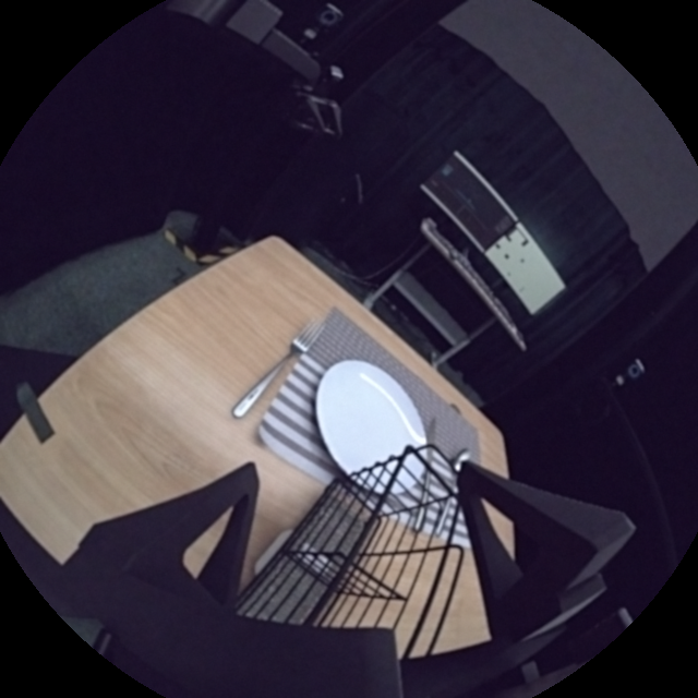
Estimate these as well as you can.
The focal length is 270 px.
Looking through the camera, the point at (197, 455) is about 21.1 centimeters away.
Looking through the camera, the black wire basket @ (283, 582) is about 12.8 centimeters away.
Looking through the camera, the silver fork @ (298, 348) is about 37.4 centimeters away.
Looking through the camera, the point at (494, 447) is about 60.7 centimeters away.
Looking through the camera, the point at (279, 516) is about 22.5 centimeters away.
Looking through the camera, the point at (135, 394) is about 19.9 centimeters away.
